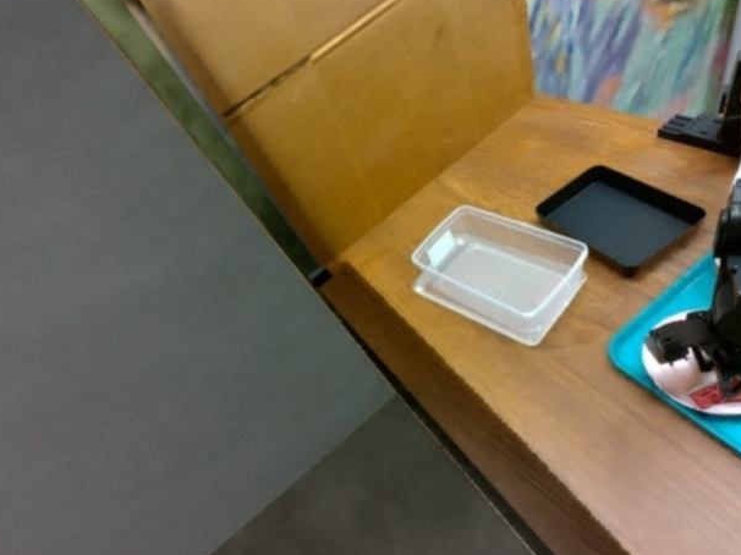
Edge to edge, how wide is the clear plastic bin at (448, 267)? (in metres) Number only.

0.200

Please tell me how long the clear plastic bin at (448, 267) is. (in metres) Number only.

0.323

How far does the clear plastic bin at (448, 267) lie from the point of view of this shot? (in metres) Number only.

1.020

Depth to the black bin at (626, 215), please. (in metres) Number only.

0.908

